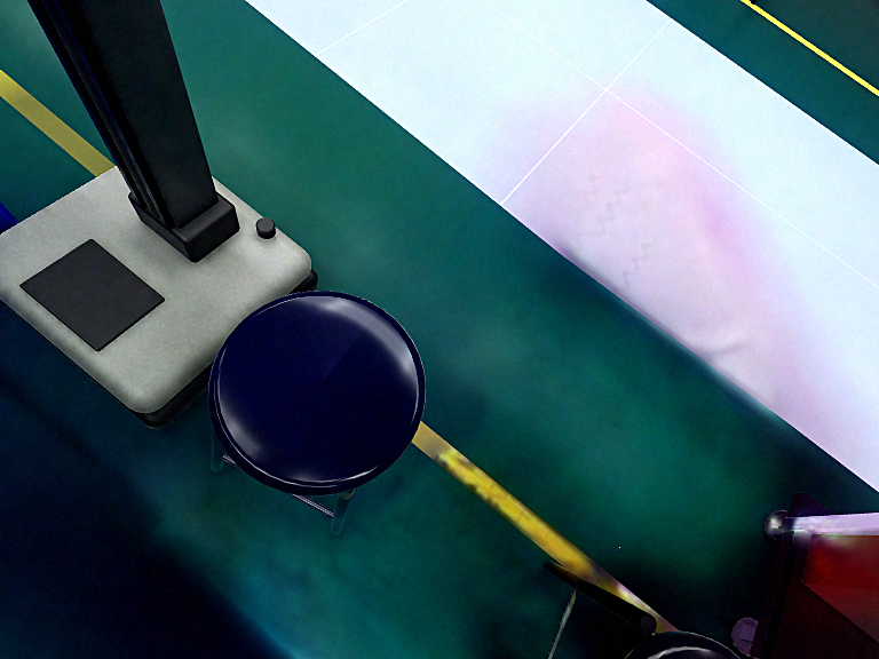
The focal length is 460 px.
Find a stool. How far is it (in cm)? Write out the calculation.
Pixel: (333, 370)
Opposite edges: (219, 347), (406, 448)
Apparent size = √((406 − 219)² + (448 − 347)²) = 213 px
Real size ≈ 30.6 cm
Depth = focal length × real size / apparent size = 460 × 30.6 / 213 = 66.1 cm
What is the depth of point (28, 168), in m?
1.164
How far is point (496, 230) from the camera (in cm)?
143.9
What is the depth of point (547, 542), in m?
1.104
